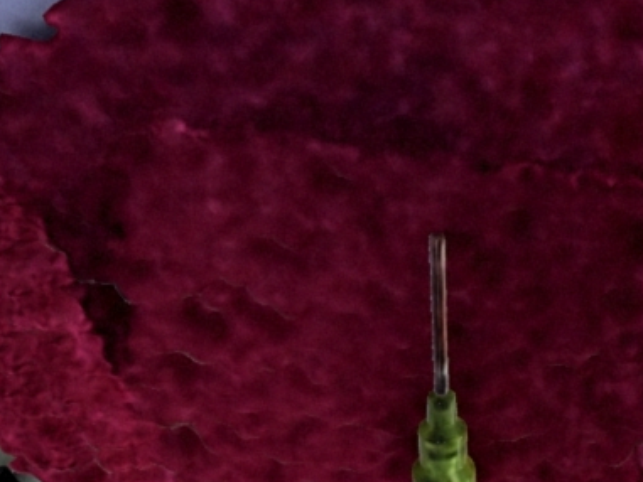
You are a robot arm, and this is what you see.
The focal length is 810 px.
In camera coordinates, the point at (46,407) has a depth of 119 millimeters.
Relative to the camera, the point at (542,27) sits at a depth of 89 millimeters.
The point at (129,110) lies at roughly 100 millimeters from the camera.
